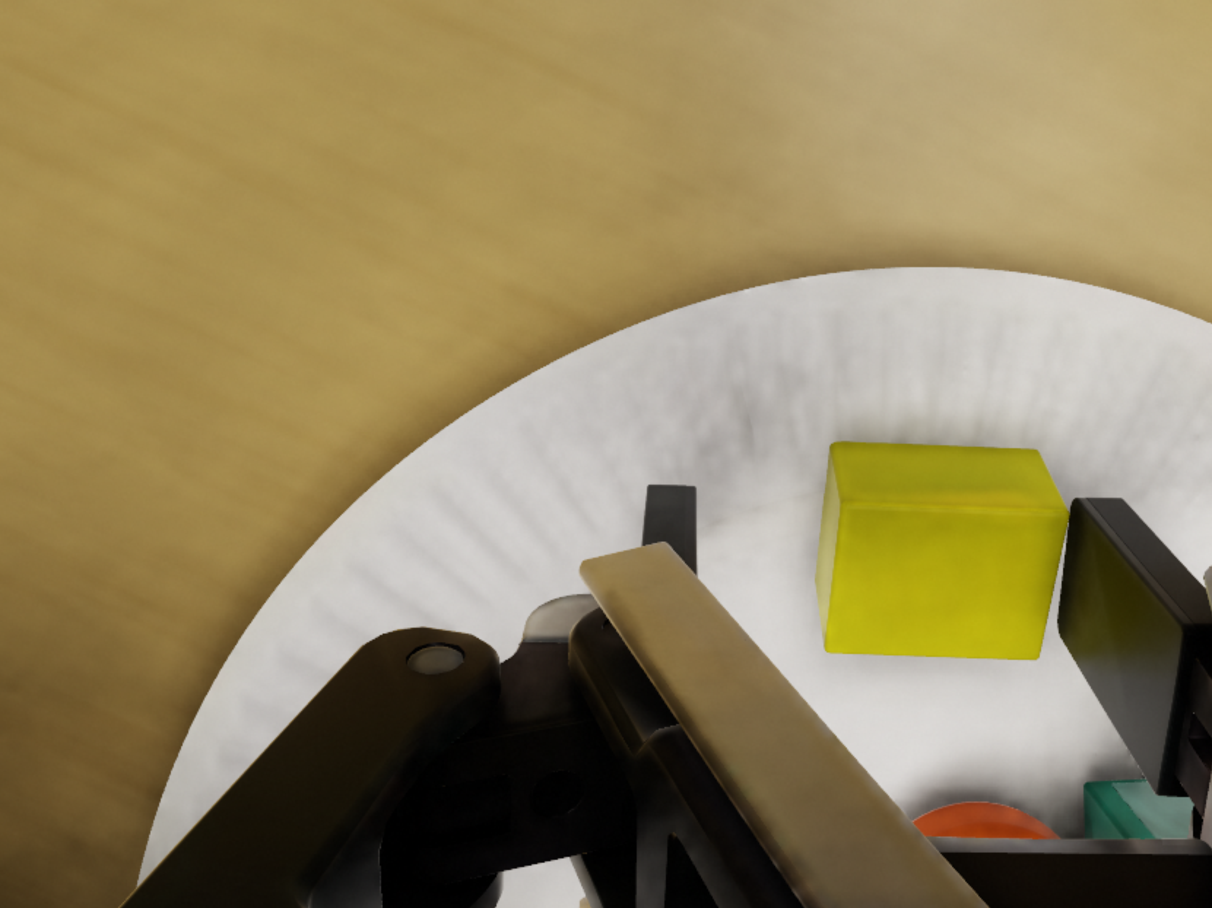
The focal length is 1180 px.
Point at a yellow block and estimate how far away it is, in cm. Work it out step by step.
Position in the image: (939, 558)
Edges: (817, 546), (1060, 556)
Size in pixels = √((1060 - 817)² + (556 - 546)²) = 243 px
Real size ≈ 3.4 cm
Distance from the camera = focal length · real size / size in pixels = 1180 · 3.4 / 243 = 16.5 cm
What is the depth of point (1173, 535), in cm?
17.8
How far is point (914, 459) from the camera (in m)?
0.17
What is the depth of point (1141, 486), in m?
0.18
